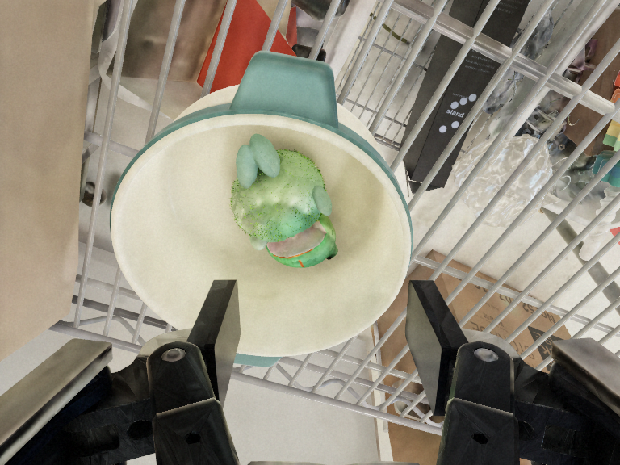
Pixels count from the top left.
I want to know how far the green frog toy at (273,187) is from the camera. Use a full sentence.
The image puts the green frog toy at (273,187) at a depth of 201 millimetres.
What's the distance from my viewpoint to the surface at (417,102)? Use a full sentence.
The depth of the surface at (417,102) is 785 millimetres.
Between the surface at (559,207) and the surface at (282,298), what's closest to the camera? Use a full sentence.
The surface at (559,207) and the surface at (282,298) differ in depth, and the closer of them is the surface at (282,298).
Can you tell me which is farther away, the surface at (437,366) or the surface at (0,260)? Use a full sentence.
Of the surface at (437,366) and the surface at (0,260), the more distant from the viewpoint is the surface at (0,260).
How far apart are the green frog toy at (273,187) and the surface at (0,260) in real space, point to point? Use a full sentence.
The estimated distance from the surface at (0,260) to the green frog toy at (273,187) is 139 millimetres.
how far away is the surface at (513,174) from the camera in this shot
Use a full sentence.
The surface at (513,174) is at a depth of 230 millimetres.
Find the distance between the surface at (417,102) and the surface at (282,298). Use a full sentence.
The estimated distance from the surface at (282,298) to the surface at (417,102) is 633 millimetres.
